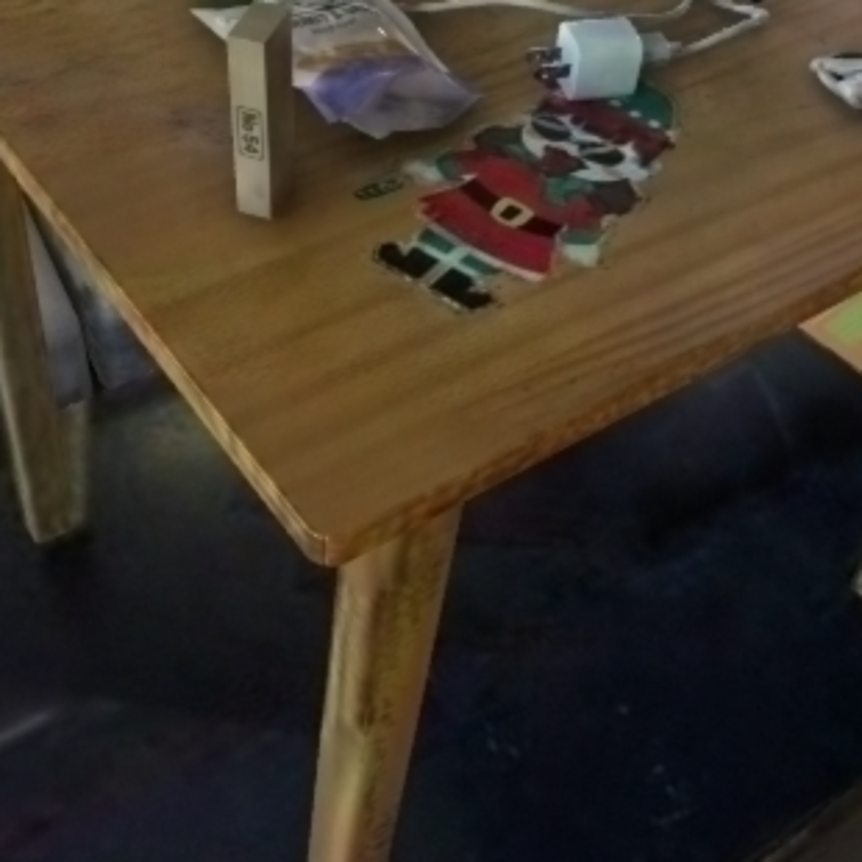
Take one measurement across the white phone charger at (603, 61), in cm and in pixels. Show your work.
Real size ≈ 3.1 cm
Edges: (601, 20), (606, 96)
Apparent size = √((606 − 601)² + (96 − 20)²) = 76 px
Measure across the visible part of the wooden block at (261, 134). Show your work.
Real size ≈ 7.9 cm
Edges: (257, 0), (264, 219)
Apparent size = √((264 − 257)² + (219 − 0)²) = 219 px
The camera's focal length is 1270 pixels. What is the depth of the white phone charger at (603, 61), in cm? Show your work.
Distance = focal length × real size / apparent size = 1270 × 3.1 / 76 = 51.8 cm
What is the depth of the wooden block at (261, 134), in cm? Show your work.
Distance = focal length × real size / apparent size = 1270 × 7.9 / 219 = 45.8 cm
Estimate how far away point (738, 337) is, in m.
0.462
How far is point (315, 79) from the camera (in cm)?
50.1
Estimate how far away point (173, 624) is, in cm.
98.1
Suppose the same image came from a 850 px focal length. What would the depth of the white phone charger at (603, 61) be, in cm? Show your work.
Distance = focal length × real size / apparent size = 850 × 3.1 / 76 = 34.7 cm
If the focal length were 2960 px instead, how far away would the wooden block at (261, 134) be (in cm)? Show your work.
Distance = focal length × real size / apparent size = 2960 × 7.9 / 219 = 106.8 cm
